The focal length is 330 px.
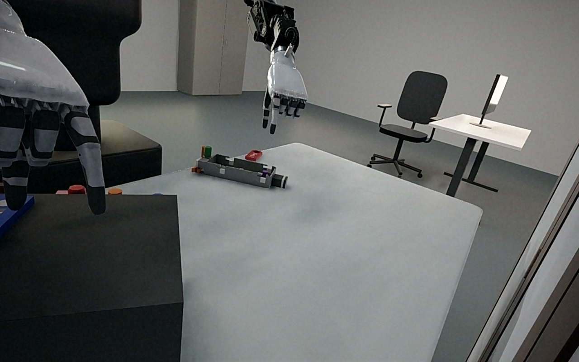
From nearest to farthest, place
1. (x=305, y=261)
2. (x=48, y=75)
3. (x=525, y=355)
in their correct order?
(x=525, y=355)
(x=48, y=75)
(x=305, y=261)

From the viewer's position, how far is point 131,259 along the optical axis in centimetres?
28.0

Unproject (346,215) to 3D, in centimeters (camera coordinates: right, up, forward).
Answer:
(12.0, -7.3, 70.2)

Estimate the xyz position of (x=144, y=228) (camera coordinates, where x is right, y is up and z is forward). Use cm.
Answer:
(-14.1, -4.6, 32.4)

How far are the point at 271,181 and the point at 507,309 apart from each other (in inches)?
22.01

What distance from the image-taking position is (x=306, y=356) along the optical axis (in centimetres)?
36.8

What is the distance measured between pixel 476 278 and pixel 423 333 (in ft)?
6.551

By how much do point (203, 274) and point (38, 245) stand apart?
0.219m

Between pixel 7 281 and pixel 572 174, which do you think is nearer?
pixel 7 281

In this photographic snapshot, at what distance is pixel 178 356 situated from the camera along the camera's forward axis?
26.7cm

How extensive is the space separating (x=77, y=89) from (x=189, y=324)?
27.1 centimetres

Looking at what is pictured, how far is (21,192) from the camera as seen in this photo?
0.922 ft

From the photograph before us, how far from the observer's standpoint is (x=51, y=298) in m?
0.230

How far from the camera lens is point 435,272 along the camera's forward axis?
0.562m

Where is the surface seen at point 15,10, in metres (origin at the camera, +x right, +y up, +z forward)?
(-0.489, 0.303, 0.593)

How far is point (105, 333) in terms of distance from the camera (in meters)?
0.236

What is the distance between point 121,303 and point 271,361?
188 mm

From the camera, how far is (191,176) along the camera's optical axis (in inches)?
29.65

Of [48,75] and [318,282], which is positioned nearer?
[48,75]

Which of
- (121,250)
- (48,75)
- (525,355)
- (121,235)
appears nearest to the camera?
(525,355)

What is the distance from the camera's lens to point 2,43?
0.236m

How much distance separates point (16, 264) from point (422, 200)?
0.812 meters
